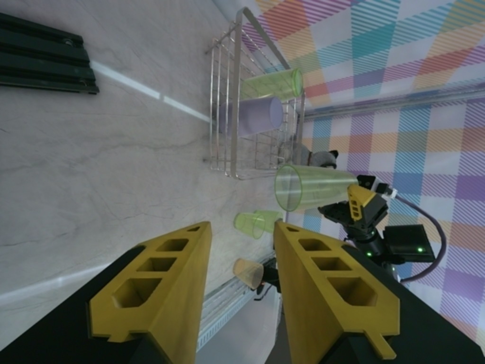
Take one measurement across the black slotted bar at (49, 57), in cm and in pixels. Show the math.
True size: about 6.6 cm
Edges: (46, 90), (52, 27)
Apparent size = sqrt((52 - 46)^2 + (90 - 27)^2) = 63 px
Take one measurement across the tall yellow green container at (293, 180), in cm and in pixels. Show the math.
True size: about 7.2 cm
Edges: (314, 207), (317, 166)
Apparent size = sqrt((317 - 314)^2 + (207 - 166)^2) = 41 px
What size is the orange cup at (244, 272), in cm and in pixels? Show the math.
True size: about 9.9 cm
Edges: (233, 268), (261, 278)
Apparent size = sqrt((261 - 233)^2 + (278 - 268)^2) = 30 px
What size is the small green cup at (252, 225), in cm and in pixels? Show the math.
True size: about 9.9 cm
Edges: (233, 223), (264, 227)
Apparent size = sqrt((264 - 233)^2 + (227 - 223)^2) = 31 px
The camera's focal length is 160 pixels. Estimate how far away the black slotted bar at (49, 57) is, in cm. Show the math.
Depth = focal length * true size / apparent size = 160 * 6.6 / 63 = 16.8 cm
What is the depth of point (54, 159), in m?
0.196
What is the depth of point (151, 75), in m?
0.274
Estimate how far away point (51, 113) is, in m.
0.191
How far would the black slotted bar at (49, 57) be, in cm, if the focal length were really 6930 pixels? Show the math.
Depth = focal length * true size / apparent size = 6930 * 6.6 / 63 = 726.0 cm
